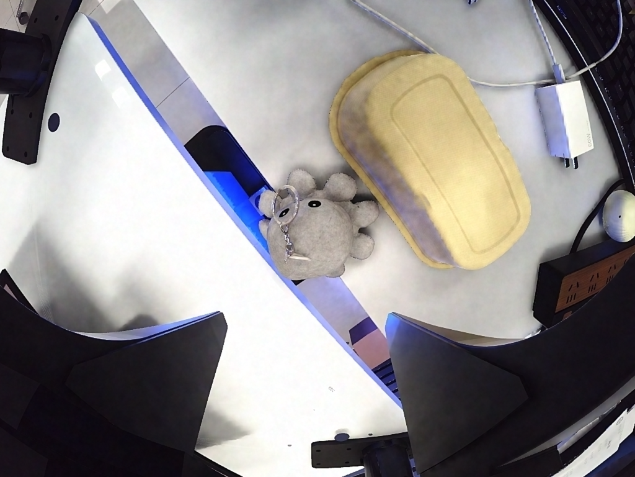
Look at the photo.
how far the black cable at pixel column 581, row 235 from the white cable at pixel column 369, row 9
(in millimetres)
313 millimeters
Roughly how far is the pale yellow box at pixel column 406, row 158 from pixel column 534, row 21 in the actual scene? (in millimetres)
223 millimeters
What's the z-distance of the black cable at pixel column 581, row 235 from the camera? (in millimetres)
238 millimeters
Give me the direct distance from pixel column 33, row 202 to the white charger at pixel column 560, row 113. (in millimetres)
512 millimeters
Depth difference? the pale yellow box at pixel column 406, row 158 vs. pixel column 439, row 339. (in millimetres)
96 millimeters
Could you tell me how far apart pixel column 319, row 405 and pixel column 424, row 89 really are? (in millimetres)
317 millimeters
